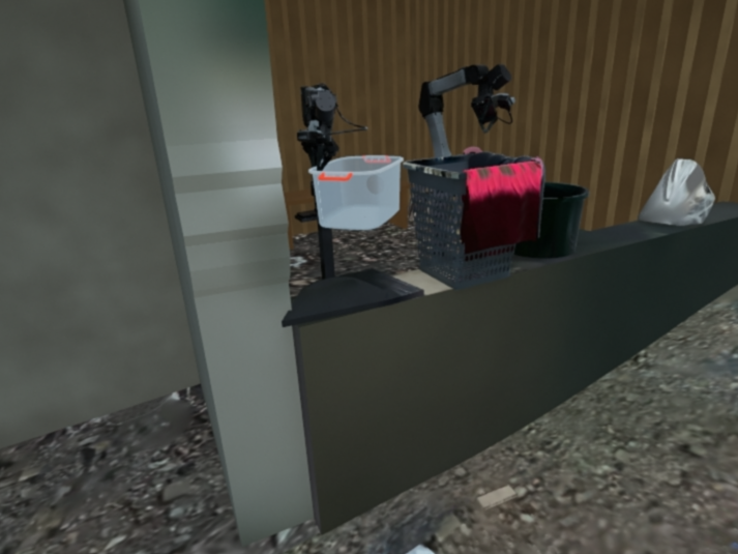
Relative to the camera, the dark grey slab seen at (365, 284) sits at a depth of 154 centimeters.
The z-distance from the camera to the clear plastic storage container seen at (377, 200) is 131 centimeters.
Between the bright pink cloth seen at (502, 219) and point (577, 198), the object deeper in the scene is point (577, 198).
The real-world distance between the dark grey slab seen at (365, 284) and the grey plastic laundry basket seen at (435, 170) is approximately 43 centimeters.
